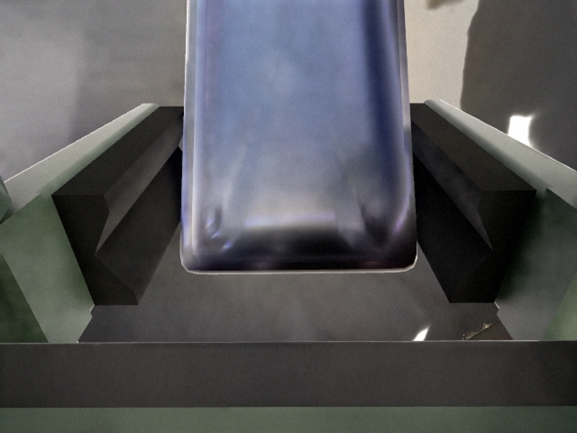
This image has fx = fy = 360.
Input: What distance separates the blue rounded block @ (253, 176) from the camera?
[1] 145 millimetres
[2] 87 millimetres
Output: 2
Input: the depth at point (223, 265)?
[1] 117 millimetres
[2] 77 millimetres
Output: 2
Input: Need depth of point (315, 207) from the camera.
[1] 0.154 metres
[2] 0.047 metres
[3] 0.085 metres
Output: 3
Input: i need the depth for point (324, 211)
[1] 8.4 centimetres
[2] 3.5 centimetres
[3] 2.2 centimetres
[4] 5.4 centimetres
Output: 1
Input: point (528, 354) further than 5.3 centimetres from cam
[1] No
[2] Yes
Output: 1
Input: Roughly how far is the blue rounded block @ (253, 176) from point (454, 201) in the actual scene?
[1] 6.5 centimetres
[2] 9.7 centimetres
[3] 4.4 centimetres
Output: 3
